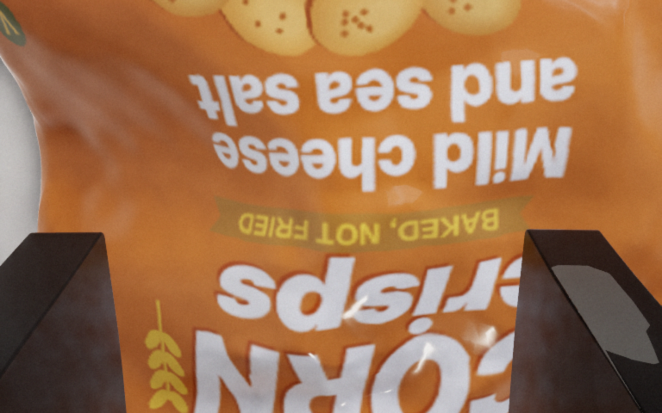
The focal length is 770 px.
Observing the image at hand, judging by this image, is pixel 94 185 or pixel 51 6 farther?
pixel 94 185

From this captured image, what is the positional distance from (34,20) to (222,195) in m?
0.040

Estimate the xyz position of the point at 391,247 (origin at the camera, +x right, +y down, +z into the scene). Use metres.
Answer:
(0.009, 0.006, 0.115)

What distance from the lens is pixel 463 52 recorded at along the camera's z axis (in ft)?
0.356

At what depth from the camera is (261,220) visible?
4.71 inches

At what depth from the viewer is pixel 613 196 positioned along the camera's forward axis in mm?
118

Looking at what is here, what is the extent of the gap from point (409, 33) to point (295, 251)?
1.45 inches

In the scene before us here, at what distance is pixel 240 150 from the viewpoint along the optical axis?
4.64 inches

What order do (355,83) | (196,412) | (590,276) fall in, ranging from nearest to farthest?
(590,276), (355,83), (196,412)

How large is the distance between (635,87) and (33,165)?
0.374 ft

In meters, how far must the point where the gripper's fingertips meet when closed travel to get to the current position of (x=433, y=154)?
0.044

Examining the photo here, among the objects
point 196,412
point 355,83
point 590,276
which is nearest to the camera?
point 590,276

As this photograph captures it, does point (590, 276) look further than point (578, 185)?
No

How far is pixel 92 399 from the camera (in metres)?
0.066

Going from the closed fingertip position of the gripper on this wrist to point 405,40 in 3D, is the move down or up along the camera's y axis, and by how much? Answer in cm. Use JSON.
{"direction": "up", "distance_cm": 3.6}

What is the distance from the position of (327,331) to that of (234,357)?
1.7 cm

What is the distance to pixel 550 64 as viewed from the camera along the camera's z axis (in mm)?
109

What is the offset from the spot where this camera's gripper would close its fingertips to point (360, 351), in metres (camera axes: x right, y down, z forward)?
(0.006, 0.011, 0.048)

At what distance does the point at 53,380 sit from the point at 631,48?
90mm

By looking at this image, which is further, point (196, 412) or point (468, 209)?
point (196, 412)

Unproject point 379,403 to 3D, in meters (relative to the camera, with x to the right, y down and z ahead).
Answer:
(0.008, 0.034, 0.132)

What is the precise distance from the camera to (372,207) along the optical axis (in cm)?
11.3

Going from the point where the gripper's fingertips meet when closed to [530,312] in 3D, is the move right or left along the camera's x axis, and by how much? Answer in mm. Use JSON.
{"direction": "right", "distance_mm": 19}

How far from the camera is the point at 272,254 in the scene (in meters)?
0.118

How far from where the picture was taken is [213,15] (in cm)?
11.0

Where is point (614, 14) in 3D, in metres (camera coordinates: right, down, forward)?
(0.040, -0.027, 0.108)

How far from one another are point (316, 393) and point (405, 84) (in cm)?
5.5
